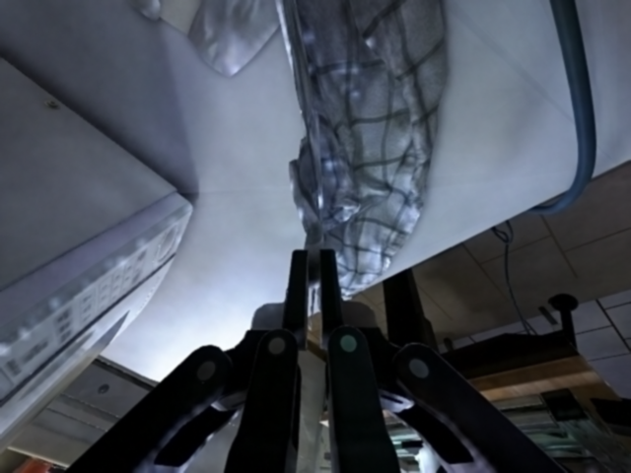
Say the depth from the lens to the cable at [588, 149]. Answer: 15 cm
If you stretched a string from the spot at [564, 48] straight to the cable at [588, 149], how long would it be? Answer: 7 cm
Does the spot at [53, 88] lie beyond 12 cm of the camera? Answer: Yes
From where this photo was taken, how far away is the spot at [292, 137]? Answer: 20 cm
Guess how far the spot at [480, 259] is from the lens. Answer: 109 cm
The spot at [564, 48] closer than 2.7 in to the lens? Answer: No
